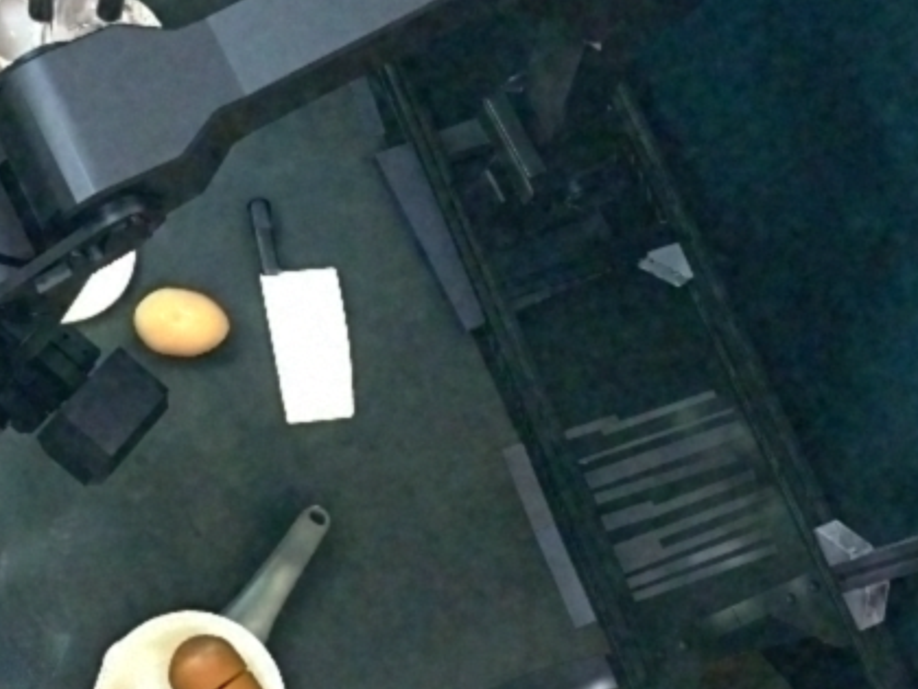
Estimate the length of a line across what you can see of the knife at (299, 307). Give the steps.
True size: about 5.2 cm
Endpoints: (266, 314), (340, 300)
Apparent size = sqrt((340 - 266)^2 + (314 - 300)^2) = 75 px
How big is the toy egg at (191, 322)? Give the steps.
True size: about 5.7 cm
Endpoints: (135, 322), (226, 322)
Apparent size = 226 - 135 = 91 px
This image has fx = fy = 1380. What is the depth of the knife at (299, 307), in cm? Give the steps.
Distance from the camera = focal length * true size / apparent size = 1380 * 5.2 / 75 = 95.7 cm
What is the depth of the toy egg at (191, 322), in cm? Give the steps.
Distance from the camera = focal length * true size / apparent size = 1380 * 5.7 / 91 = 86.4 cm
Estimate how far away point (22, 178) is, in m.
0.524
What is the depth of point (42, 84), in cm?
51.4
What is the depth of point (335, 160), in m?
0.970
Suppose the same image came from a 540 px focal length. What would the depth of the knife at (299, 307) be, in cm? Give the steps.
Distance from the camera = focal length * true size / apparent size = 540 * 5.2 / 75 = 37.4 cm
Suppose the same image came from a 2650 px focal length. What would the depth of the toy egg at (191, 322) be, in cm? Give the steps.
Distance from the camera = focal length * true size / apparent size = 2650 * 5.7 / 91 = 166.0 cm
